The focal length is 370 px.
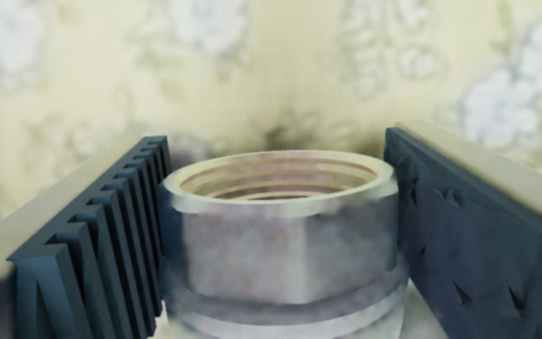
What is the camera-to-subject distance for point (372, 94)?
0.090m

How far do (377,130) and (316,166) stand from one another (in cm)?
2.8

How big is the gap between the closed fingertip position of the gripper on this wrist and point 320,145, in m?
0.025

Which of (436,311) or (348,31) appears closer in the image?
(436,311)

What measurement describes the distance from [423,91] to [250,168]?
49 mm

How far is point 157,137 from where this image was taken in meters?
0.067

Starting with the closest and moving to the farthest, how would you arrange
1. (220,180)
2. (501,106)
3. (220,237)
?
1. (220,237)
2. (220,180)
3. (501,106)

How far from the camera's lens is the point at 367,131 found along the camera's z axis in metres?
0.092

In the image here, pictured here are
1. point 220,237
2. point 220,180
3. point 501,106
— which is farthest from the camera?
point 501,106

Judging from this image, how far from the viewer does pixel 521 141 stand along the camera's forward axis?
0.095 meters

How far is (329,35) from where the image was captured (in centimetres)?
8.7

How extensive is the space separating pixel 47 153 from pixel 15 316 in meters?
0.070

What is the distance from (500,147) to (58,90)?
0.110 m

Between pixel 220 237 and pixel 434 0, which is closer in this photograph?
pixel 220 237

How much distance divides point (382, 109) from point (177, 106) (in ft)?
0.165

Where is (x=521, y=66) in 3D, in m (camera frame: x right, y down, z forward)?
(0.062, -0.025, 0.091)

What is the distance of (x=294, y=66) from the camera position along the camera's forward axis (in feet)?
0.289

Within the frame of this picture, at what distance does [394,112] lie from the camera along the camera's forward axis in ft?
0.300

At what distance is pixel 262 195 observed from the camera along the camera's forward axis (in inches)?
2.96

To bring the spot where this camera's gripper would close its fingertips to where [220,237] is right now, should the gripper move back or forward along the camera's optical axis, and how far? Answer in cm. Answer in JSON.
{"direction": "back", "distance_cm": 2.9}

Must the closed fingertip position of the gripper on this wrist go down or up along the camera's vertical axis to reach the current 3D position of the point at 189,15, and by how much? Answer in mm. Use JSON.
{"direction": "up", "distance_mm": 39}

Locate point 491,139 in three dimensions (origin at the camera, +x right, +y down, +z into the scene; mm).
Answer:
(56, -8, 94)

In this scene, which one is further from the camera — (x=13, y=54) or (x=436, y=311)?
(x=13, y=54)

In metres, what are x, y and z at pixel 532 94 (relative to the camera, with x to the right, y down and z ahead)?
(0.065, -0.019, 0.092)

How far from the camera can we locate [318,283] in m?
0.043

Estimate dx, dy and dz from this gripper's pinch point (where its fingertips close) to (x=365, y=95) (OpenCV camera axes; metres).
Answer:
(0.022, -0.022, 0.018)

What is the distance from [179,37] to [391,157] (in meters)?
0.055
